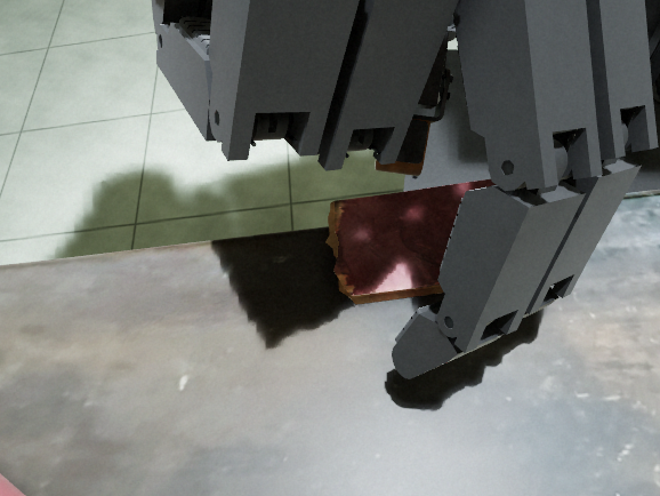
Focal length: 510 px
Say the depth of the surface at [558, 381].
about 20.6 centimeters
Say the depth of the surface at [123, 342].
about 23.1 centimeters
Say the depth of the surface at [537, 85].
about 11.8 centimeters
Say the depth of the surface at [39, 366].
about 22.9 centimeters
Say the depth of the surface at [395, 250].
about 23.7 centimeters
